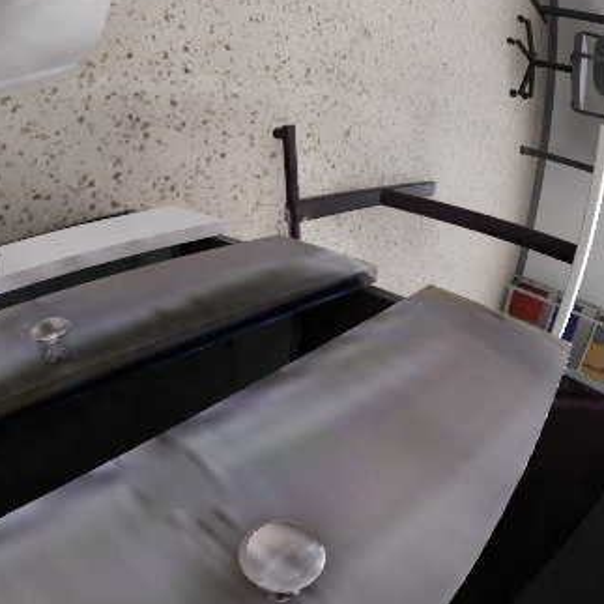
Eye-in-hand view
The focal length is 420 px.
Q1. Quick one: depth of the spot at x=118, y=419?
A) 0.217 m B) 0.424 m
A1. B)

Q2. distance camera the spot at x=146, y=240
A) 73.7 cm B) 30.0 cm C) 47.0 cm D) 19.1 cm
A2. C)

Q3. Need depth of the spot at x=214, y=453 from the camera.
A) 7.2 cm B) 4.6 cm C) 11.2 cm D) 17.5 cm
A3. D)

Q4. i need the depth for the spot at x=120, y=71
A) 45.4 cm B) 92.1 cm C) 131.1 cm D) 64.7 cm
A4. D)

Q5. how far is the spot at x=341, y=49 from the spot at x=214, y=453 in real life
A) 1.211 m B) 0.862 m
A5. A)

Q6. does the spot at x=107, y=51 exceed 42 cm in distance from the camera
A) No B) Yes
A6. B)

